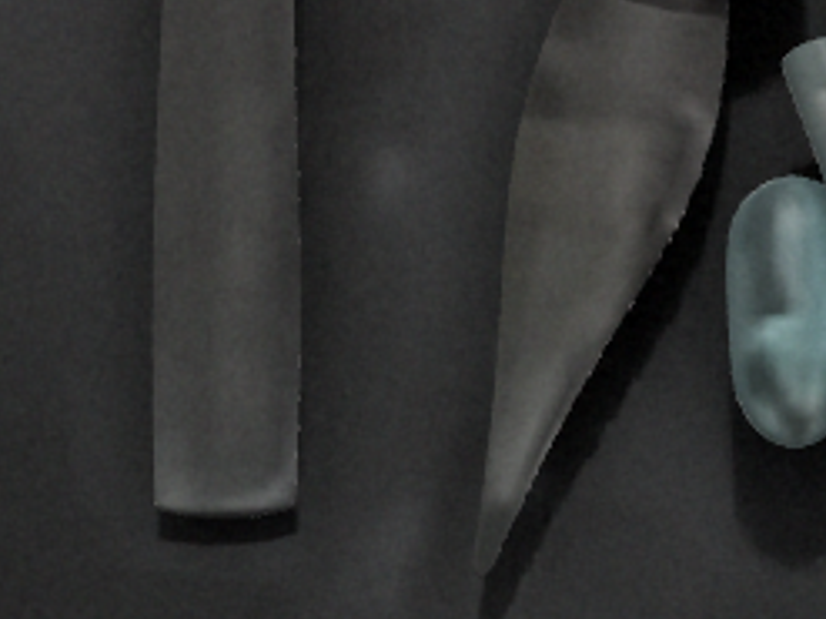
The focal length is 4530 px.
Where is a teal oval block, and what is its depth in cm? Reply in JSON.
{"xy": [807, 296], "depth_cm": 46.8}
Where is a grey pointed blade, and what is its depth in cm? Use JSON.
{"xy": [586, 242], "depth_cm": 47.7}
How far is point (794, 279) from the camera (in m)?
0.469
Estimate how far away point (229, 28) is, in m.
0.485
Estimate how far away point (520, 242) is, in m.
0.478
